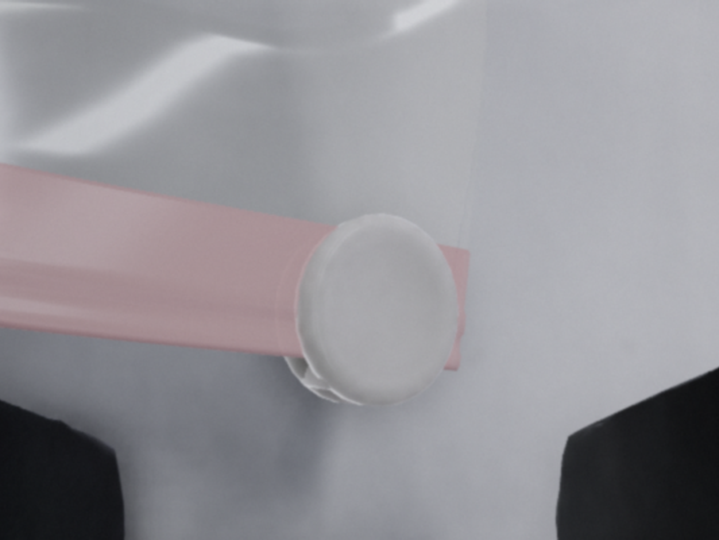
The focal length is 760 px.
farther target (pixel (74, 351), pixel (611, 470)): Pixel (74, 351)
pixel (660, 375) to pixel (542, 346) straight line: 2.3 cm
pixel (594, 84) depth: 14.1 cm
farther one between pixel (147, 446) and pixel (660, 375): Pixel (660, 375)
pixel (544, 272) observed depth: 12.1 cm
